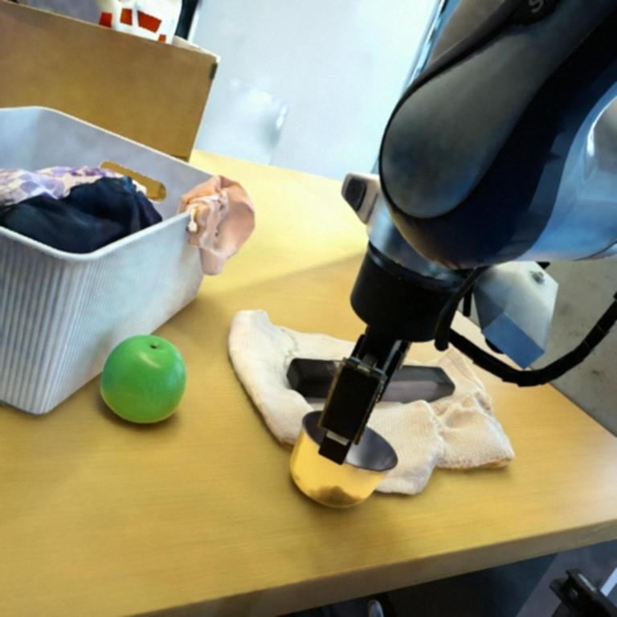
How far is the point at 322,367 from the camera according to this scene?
0.76 meters

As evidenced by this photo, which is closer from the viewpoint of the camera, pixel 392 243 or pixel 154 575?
pixel 392 243

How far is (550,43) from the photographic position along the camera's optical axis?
263mm

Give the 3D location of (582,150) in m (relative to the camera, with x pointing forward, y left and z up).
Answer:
(0.284, -0.116, 0.067)

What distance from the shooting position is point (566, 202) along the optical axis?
0.978 ft

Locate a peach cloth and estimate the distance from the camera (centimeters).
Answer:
(211,224), 74.2 centimeters

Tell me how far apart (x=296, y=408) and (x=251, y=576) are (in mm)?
214

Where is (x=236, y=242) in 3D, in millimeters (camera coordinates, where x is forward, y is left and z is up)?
(784, 84, 78)

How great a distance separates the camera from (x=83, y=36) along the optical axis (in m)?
0.95

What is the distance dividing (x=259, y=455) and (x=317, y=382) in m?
0.13

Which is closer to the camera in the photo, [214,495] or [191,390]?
[214,495]

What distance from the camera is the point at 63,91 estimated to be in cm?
97.9

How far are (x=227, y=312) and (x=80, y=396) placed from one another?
298 mm

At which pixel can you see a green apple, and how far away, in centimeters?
(132, 370), 58.8 centimeters

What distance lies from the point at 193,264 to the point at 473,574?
76.0 centimetres

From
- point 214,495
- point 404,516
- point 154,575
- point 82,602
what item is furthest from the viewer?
point 404,516

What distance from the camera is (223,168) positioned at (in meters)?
1.58

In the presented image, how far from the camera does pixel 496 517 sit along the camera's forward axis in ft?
2.23

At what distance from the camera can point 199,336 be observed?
809 millimetres
